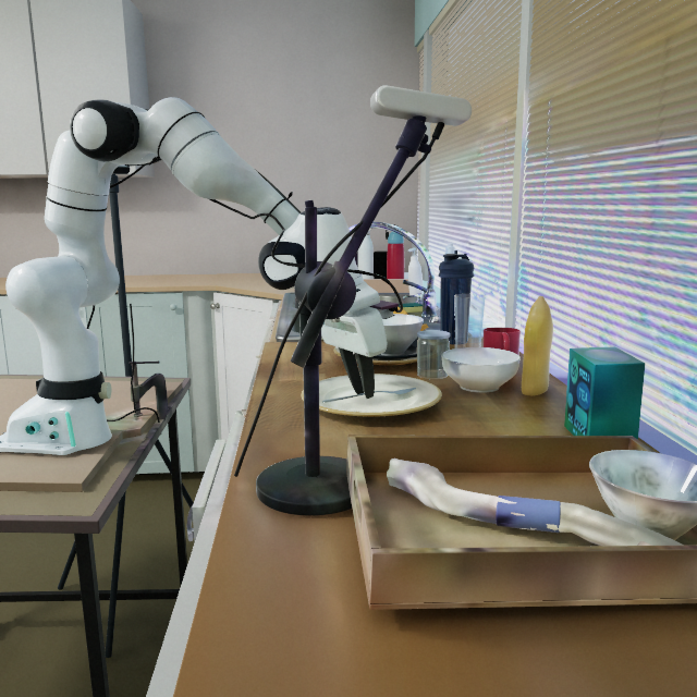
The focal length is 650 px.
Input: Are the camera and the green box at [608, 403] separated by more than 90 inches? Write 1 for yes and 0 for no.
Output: 0
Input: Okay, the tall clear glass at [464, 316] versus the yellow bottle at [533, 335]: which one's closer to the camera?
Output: The yellow bottle
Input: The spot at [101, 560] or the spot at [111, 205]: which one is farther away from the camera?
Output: The spot at [101, 560]
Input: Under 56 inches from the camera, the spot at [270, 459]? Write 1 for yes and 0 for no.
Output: 1
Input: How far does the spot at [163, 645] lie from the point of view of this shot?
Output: 23.6 inches
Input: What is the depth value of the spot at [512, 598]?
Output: 22.8 inches
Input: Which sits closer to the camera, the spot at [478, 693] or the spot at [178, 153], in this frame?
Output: The spot at [478, 693]
